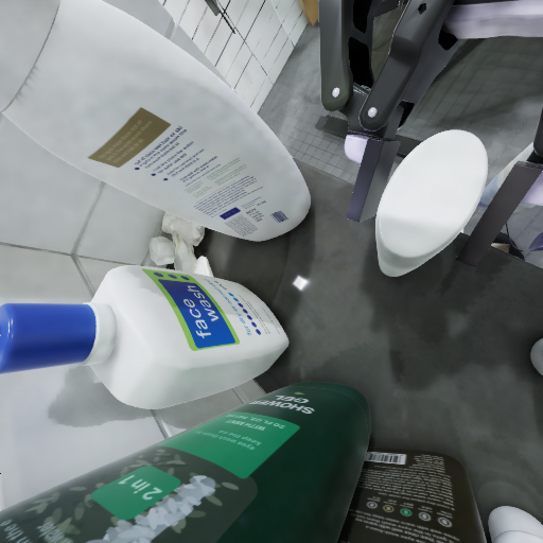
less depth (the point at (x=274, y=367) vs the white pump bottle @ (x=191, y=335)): The white pump bottle @ (x=191, y=335).
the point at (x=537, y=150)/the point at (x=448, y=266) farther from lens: The point at (x=448, y=266).
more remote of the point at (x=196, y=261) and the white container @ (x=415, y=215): The point at (x=196, y=261).
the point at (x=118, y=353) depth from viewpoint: 13.3 cm.
